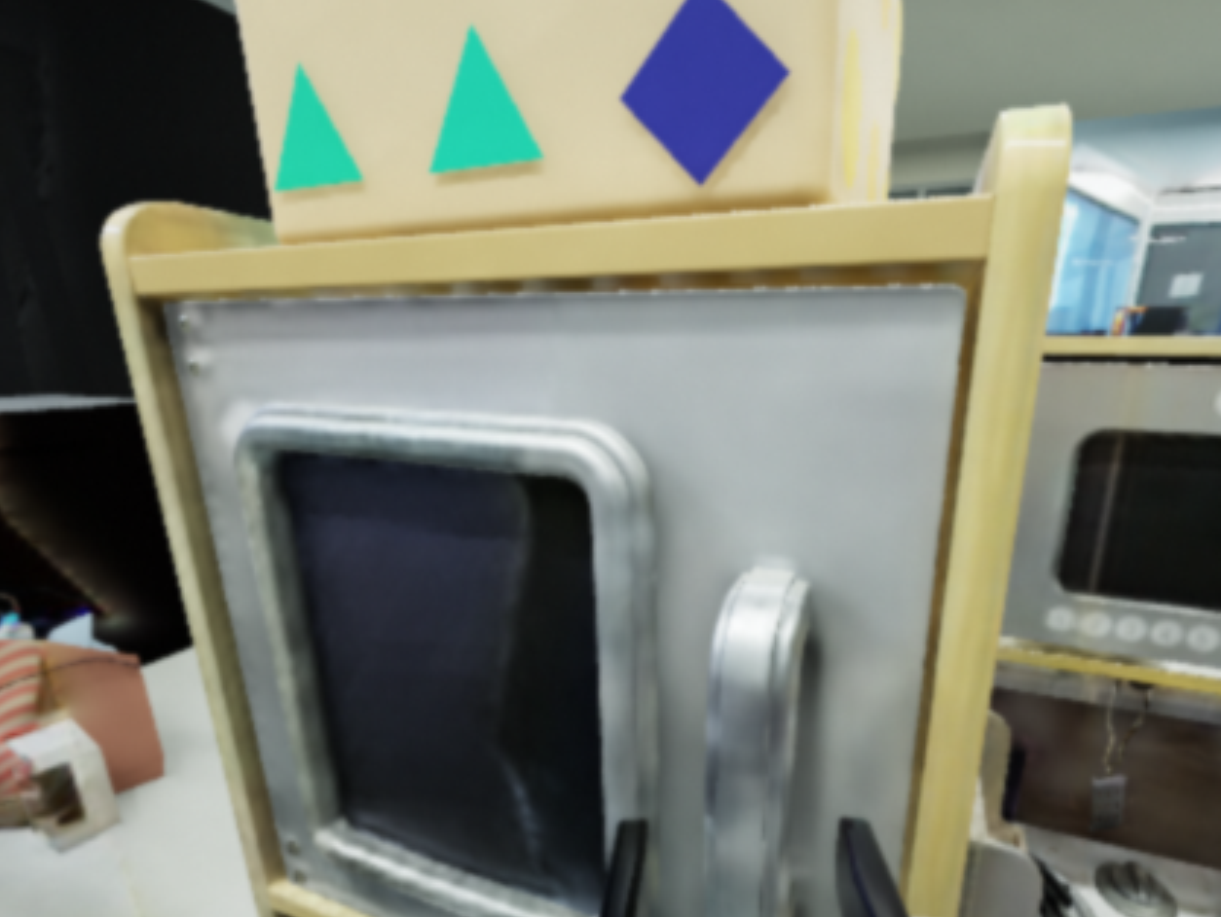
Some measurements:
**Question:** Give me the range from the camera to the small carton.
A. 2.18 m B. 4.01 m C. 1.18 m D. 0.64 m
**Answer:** C.

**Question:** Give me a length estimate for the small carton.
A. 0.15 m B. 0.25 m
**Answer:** B.

